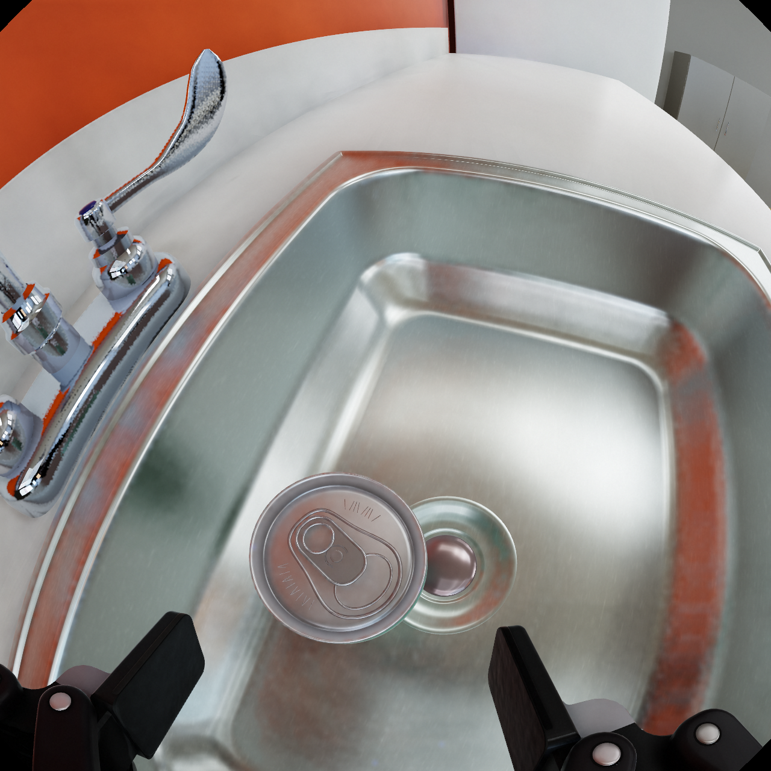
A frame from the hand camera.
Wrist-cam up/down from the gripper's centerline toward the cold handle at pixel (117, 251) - up
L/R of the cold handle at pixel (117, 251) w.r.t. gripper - left
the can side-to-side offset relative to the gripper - 0.5 cm to the left
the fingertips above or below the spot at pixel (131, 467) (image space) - below
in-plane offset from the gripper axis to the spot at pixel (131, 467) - 8.6 cm to the left, then 3.5 cm up
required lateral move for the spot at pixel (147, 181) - left
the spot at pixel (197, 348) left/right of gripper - left
